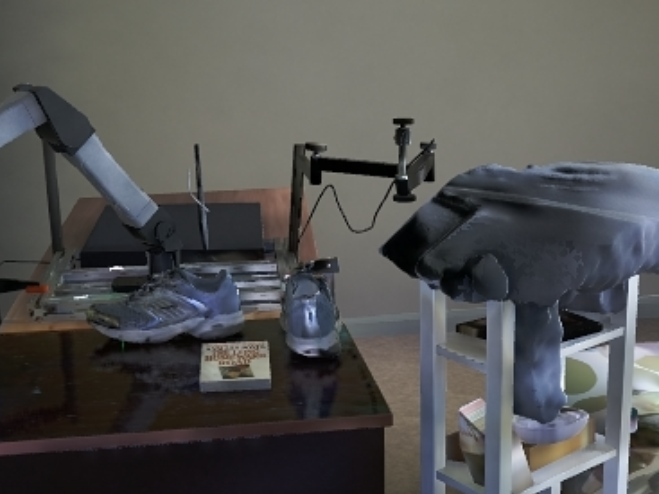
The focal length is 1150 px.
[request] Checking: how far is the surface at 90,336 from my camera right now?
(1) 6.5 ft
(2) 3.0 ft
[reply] (1) 6.5 ft
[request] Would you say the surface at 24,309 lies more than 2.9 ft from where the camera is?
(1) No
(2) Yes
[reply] (2) Yes
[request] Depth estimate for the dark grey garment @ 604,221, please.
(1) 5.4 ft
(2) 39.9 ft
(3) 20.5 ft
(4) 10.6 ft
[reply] (1) 5.4 ft
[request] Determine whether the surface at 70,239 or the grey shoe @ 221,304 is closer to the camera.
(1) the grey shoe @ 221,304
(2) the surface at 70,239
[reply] (1) the grey shoe @ 221,304
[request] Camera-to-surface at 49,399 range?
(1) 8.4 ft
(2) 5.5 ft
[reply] (2) 5.5 ft
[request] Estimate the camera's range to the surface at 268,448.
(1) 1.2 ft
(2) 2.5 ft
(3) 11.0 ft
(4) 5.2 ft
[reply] (4) 5.2 ft
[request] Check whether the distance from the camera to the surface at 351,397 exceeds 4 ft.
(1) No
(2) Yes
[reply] (2) Yes
